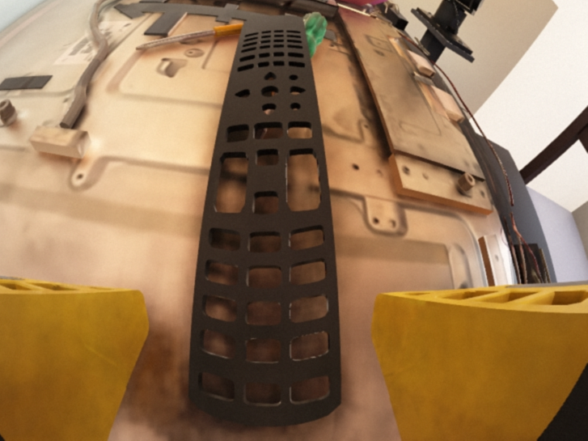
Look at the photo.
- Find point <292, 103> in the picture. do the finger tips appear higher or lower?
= lower
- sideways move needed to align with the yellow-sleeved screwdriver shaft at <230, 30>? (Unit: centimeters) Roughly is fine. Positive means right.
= -3
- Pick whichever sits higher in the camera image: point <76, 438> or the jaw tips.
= the jaw tips
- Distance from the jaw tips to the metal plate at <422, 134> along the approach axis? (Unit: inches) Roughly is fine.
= 4
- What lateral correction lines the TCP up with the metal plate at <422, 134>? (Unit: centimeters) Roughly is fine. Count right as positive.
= 11
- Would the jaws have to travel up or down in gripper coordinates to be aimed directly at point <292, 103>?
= up
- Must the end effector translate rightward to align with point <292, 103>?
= yes
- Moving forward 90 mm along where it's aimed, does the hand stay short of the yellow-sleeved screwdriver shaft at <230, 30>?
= yes
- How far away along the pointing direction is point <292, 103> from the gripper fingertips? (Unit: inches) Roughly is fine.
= 3
